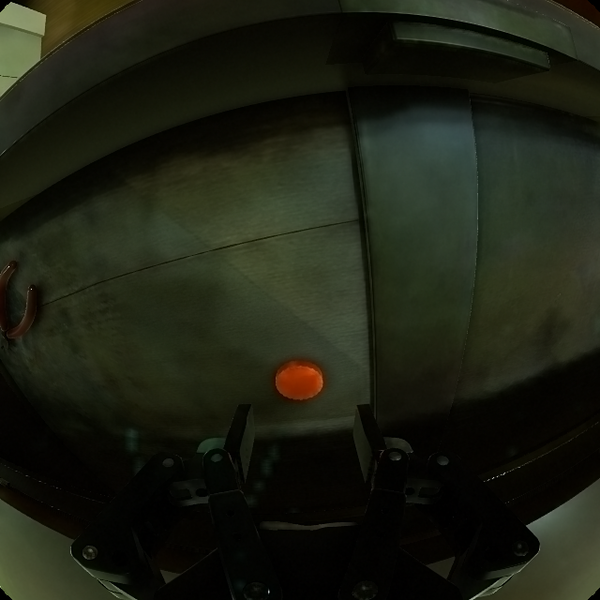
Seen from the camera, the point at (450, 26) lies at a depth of 1.6 in.
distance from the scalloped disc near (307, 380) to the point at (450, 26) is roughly 7.6 in
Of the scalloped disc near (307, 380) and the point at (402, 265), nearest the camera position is the point at (402, 265).
